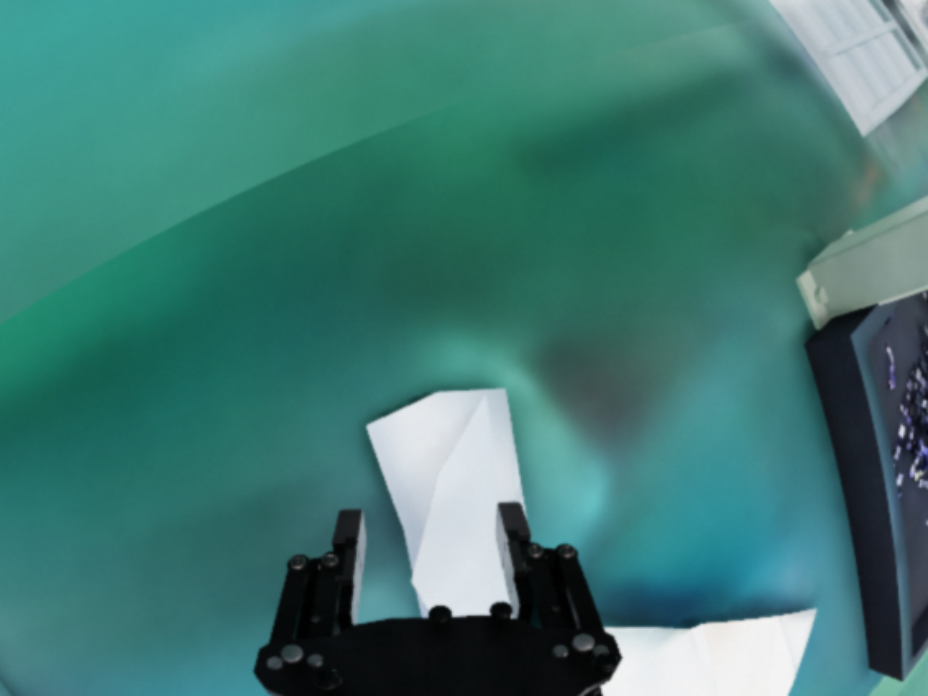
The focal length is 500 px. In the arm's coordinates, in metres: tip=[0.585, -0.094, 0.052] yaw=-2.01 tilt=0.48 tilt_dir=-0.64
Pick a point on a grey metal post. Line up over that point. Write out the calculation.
Grey metal post: pixel (879, 258)
Going straight down, the gripper lands at: (421, 505)
Offset right in the picture ≈ 0.249 m
Offset up in the picture ≈ 0.095 m
Picture right, in the arm's axes = (cos(yaw), sin(yaw)) = (cos(-2.01), sin(-2.01)) = (-0.425, -0.905)
Picture up, in the arm's axes = (-sin(yaw), cos(yaw)) = (0.905, -0.425)
Move = offset right · picture right + offset up · picture up = 0.249 · (-0.425, -0.905) + 0.095 · (0.905, -0.425) = (-0.020, -0.266) m
Goal = tip + move = (0.585, -0.094) + (-0.020, -0.266) = (0.565, -0.360) m
Length of the move = √((-0.020)² + (-0.266)²) = 0.267 m
Lined up to begin with (within 0.02 m)? 0.267 ≥ 0.02, so no
